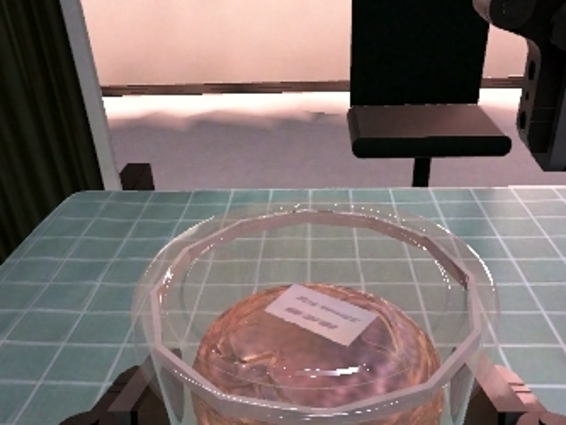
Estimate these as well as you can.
closer one (the surface at (541, 107), the surface at (418, 21)) = surface at (541, 107)
farther target (the surface at (46, 29), the office chair at (408, 11)) = office chair at (408, 11)
real distance the office chair at (408, 11) to the surface at (46, 29) (m) = 1.0
the surface at (41, 160) depth estimate (m) = 1.0
camera proximity the surface at (0, 12) vs the surface at (417, 41) = surface at (0, 12)
